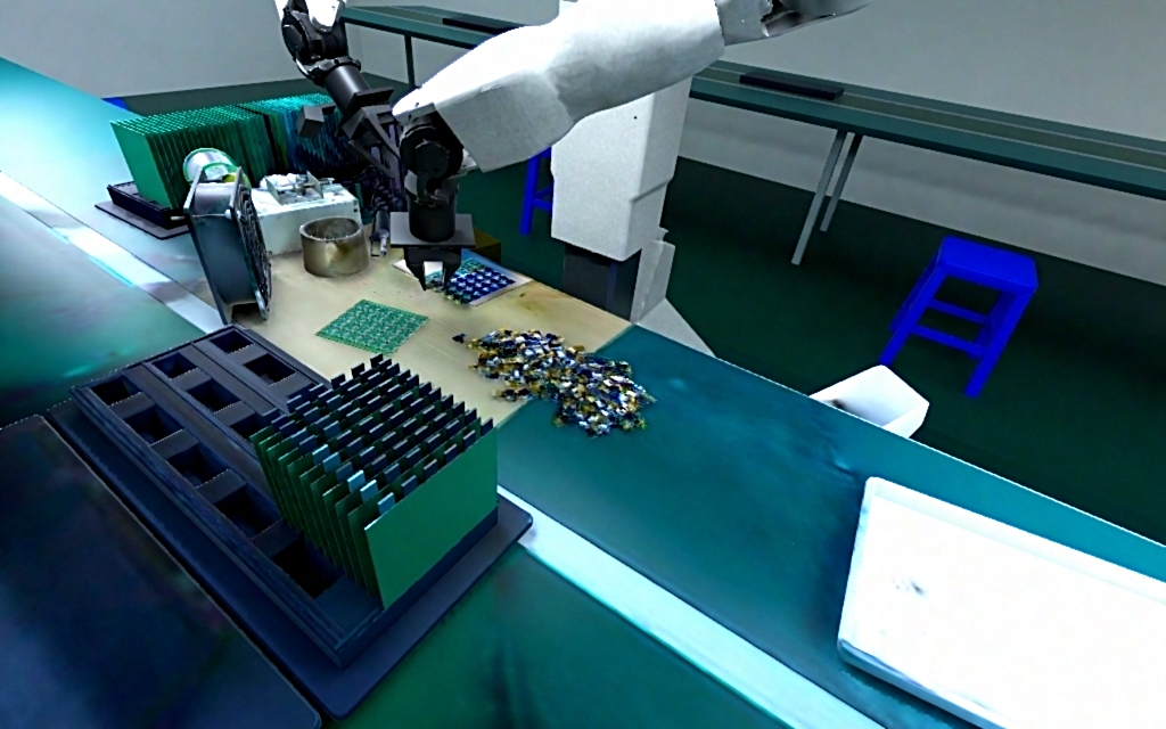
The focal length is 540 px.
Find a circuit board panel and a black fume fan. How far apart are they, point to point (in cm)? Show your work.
Circuit board panel: at (483, 273), depth ≈ 88.7 cm
Black fume fan: at (248, 270), depth ≈ 68.0 cm
Offset in the image plane ≈ 25.8 cm
Depth offset = 88.7 − 68.0 = 20.7 cm
Total distance = √(offset in the image plane² + depth offset²) = √(25.8² + 20.7²) = 33.1 cm
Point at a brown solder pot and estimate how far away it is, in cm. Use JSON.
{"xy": [343, 248], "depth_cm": 82.5}
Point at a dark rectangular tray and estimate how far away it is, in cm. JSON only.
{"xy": [199, 464], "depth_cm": 52.5}
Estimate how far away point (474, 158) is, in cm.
58.6
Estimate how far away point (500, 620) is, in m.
0.441
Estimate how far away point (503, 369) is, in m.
0.696
